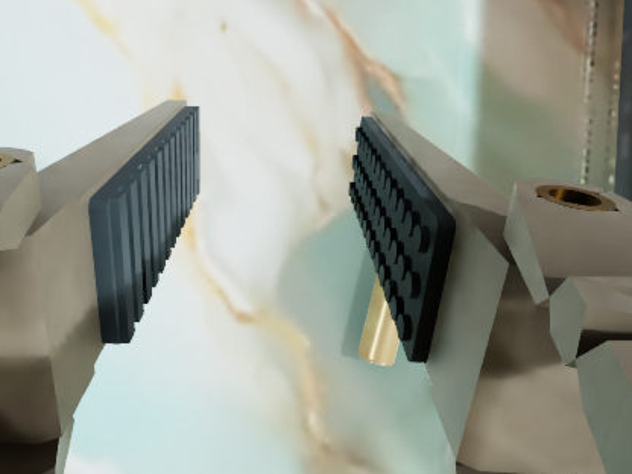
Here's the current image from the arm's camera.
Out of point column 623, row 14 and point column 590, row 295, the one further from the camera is point column 623, row 14.
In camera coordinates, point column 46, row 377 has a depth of 4.3 cm.
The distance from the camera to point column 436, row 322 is 5.7 cm.
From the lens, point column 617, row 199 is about 4.3 cm away.
